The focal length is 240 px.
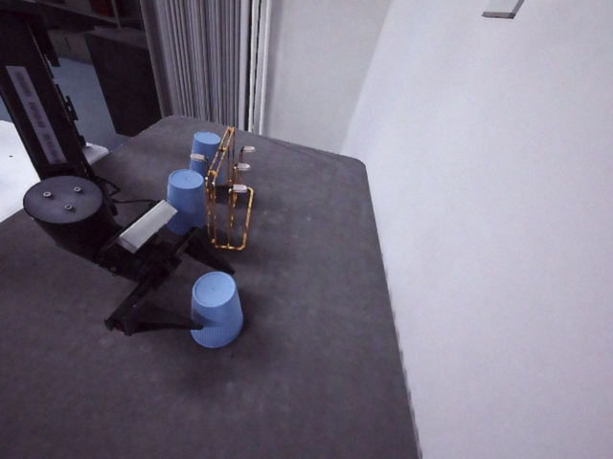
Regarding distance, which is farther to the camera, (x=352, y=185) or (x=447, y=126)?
(x=352, y=185)

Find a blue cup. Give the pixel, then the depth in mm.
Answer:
(207,295), 324 mm

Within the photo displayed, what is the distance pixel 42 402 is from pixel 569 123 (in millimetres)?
679

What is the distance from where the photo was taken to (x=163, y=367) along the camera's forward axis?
345mm

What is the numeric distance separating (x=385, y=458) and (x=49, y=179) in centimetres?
53.1

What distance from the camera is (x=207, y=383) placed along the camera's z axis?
34.2 centimetres

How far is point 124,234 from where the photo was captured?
0.253 m

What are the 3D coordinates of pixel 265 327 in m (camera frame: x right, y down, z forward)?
(-0.071, 0.172, 0.417)

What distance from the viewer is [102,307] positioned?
1.259 ft

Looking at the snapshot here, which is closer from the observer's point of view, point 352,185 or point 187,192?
point 187,192

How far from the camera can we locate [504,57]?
0.352 m

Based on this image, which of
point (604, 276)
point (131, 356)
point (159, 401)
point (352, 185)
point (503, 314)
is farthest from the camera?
point (352, 185)

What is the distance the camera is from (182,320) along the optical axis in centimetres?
29.8

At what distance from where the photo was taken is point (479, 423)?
270mm

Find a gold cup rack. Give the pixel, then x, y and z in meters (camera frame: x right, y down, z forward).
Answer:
(200, 159), at (-0.215, -0.143, 0.484)

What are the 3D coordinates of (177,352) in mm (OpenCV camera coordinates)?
(-196, 187, 362)

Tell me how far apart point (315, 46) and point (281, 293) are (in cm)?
138.3

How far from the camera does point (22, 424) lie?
0.278m

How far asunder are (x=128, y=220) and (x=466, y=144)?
0.672 meters
